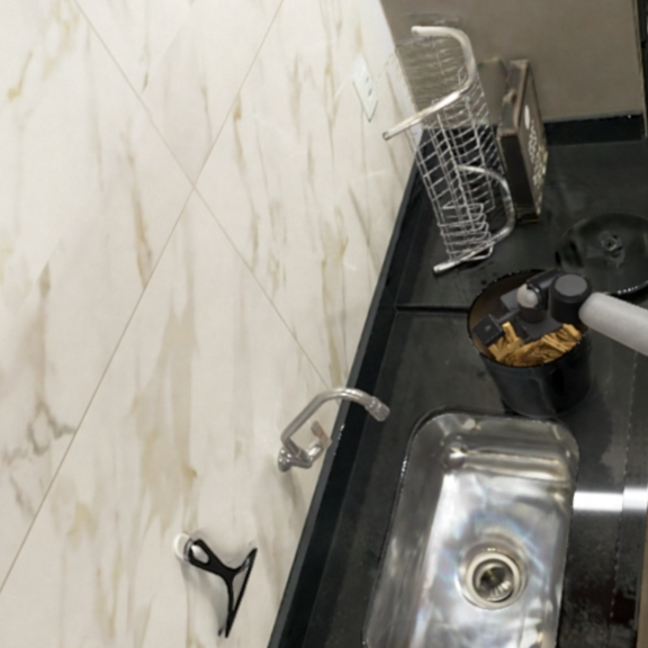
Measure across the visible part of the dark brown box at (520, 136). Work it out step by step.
Physical size ≈ 34.1 cm
Opposite edges: (508, 72), (537, 223)
Apparent size = √((537 − 508)² + (223 − 72)²) = 154 px
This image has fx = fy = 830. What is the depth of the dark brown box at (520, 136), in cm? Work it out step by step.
Depth = focal length × physical size ÷ apparent size = 830 × 34.1 ÷ 154 = 183.8 cm
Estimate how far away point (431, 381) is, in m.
1.75
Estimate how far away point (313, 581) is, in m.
1.55
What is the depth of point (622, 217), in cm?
178.6
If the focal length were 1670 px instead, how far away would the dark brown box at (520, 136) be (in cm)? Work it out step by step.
Depth = focal length × physical size ÷ apparent size = 1670 × 34.1 ÷ 154 = 369.8 cm
